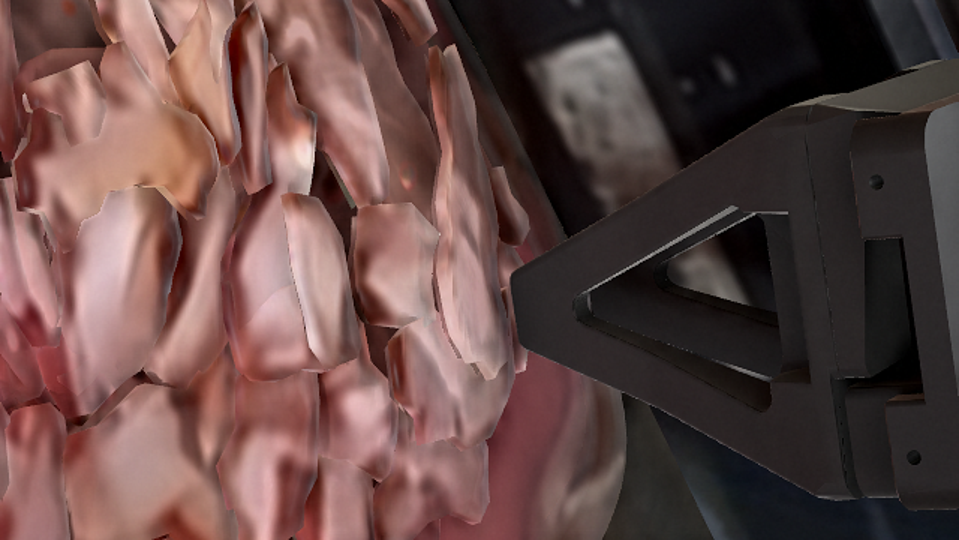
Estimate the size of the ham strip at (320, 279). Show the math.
Real size: about 3.0 cm
Endpoints: (306, 195), (336, 365)
Size in pixels = sqrt((336 - 306)^2 + (365 - 195)^2) = 173 px
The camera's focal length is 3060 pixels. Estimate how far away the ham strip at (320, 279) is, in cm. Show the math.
Distance = focal length * real size / size in pixels = 3060 * 3.0 / 173 = 53.1 cm
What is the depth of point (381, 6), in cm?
59.8
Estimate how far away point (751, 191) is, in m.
0.519
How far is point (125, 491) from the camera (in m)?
0.493
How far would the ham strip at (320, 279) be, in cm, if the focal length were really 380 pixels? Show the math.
Distance = focal length * real size / size in pixels = 380 * 3.0 / 173 = 6.6 cm
